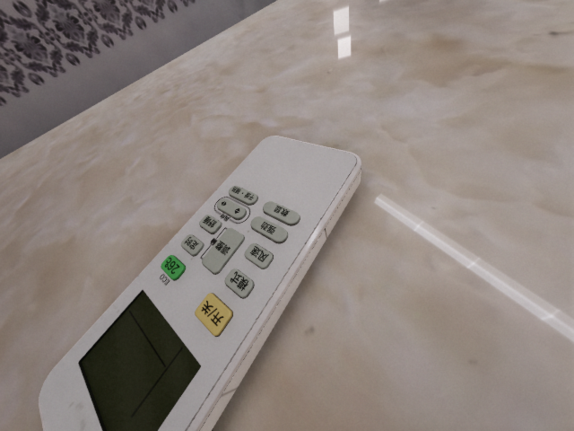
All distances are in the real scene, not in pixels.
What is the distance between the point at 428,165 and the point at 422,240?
0.04 meters

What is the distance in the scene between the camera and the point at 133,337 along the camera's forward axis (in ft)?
0.20

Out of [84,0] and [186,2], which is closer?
[84,0]

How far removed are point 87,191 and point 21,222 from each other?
0.06m

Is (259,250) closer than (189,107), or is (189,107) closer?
(259,250)

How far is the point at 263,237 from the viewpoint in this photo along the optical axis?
68 millimetres

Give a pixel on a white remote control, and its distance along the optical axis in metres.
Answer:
(197, 337), 0.056 metres

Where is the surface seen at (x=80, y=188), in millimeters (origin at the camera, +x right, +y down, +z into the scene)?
(-173, -23, 160)

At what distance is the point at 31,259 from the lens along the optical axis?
12.6 centimetres

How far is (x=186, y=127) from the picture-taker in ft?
0.55

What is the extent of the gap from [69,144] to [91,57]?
196 mm

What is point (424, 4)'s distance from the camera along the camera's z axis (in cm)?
17.1

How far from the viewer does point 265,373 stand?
0.203 feet

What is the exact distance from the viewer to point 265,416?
0.185 ft

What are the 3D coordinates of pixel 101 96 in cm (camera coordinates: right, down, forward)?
(-32.7, -21.0, 33.8)

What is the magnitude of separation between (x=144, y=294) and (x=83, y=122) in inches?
12.70

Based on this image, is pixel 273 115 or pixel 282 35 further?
pixel 282 35

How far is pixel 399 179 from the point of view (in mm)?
86
